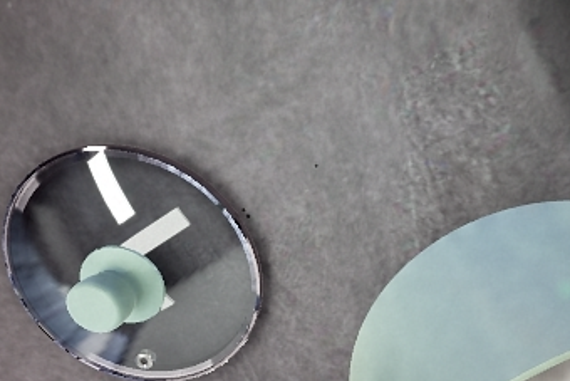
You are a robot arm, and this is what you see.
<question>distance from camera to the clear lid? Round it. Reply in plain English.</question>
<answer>Its depth is about 9 in.</answer>
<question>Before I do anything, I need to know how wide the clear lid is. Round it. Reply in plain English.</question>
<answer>I'd estimate 6 in.</answer>
